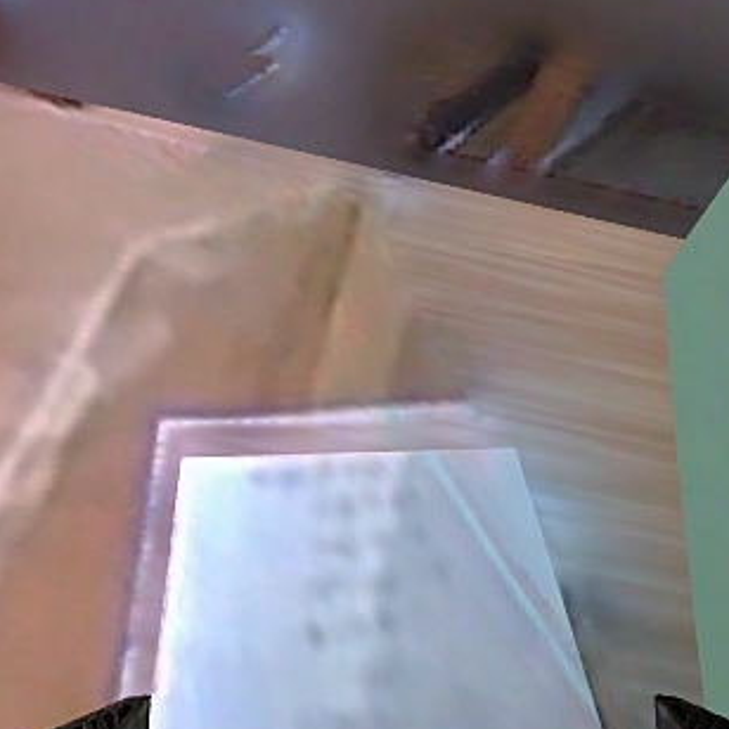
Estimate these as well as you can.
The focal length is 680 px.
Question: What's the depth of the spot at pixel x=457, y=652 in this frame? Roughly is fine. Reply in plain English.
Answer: The range from the camera to the spot at pixel x=457, y=652 is 24 centimetres.

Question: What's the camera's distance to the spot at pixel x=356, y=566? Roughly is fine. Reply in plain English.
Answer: Judging by eye, the spot at pixel x=356, y=566 is 25 centimetres from the camera.

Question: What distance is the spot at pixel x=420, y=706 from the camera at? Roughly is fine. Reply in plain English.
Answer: The spot at pixel x=420, y=706 is at a depth of 23 centimetres.

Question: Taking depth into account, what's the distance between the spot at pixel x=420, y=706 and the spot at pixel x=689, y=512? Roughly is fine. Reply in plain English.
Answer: The distance of the spot at pixel x=420, y=706 from the spot at pixel x=689, y=512 is about 13 centimetres.

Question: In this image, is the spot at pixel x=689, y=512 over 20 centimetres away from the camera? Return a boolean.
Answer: true

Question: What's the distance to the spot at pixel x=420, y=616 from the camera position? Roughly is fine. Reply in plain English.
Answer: The scene depth at the spot at pixel x=420, y=616 is 24 centimetres.

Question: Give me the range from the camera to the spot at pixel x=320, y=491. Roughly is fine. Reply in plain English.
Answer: The image puts the spot at pixel x=320, y=491 at a depth of 26 centimetres.

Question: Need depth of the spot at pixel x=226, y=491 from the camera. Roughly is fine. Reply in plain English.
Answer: The spot at pixel x=226, y=491 sits 26 centimetres from the camera.

